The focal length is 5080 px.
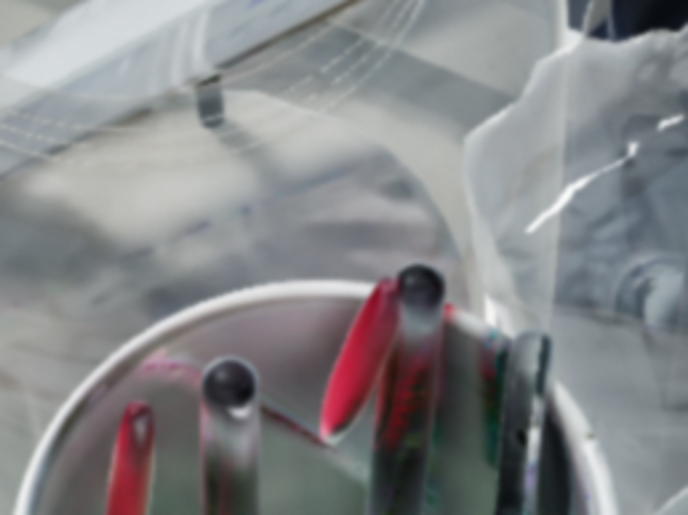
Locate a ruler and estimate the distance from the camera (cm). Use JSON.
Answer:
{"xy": [46, 60], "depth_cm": 72.9}

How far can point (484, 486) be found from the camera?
0.698m

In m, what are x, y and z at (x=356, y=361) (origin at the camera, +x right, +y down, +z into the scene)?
(0.002, 0.014, 0.661)

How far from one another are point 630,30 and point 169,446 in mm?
86

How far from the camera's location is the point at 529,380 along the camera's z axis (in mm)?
657

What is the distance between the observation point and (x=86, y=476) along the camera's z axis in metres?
0.675

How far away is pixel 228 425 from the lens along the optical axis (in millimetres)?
635

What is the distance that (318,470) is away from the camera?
27.91 inches

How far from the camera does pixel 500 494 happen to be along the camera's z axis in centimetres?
65.9

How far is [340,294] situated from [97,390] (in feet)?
0.113

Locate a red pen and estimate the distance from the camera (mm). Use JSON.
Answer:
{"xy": [406, 404], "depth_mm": 670}

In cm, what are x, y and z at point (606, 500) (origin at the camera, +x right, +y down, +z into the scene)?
(3.4, 3.1, 65.1)

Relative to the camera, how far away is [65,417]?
0.662 metres

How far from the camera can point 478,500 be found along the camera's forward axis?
702mm
